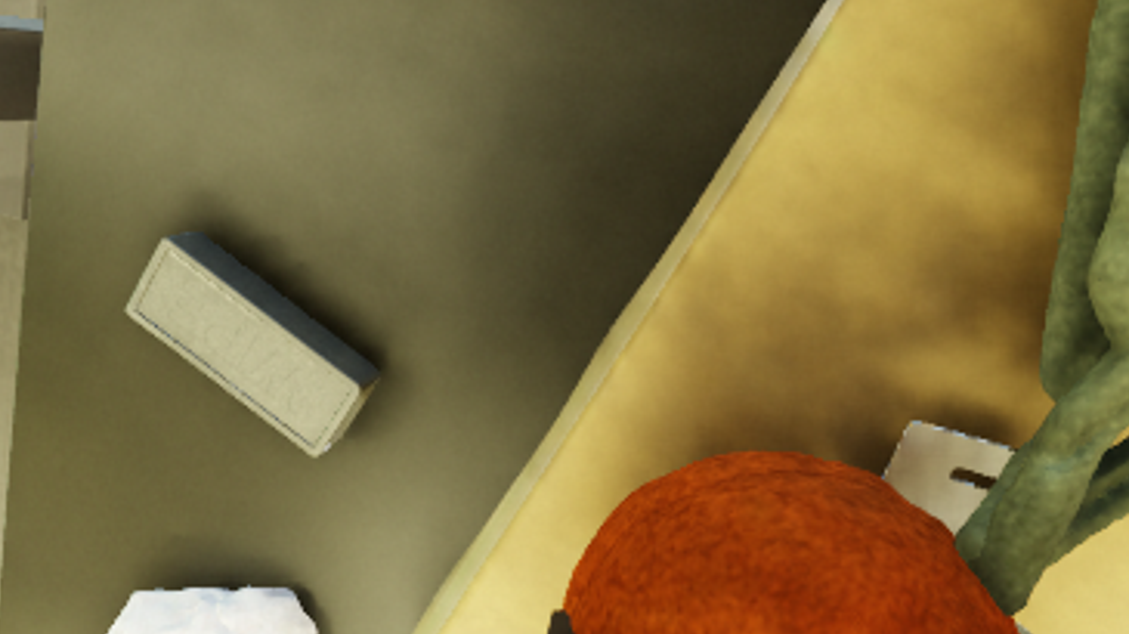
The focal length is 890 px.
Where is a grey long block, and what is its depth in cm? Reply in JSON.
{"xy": [224, 304], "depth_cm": 44.7}
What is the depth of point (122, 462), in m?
0.522
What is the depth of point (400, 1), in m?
0.418
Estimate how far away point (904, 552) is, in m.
0.124
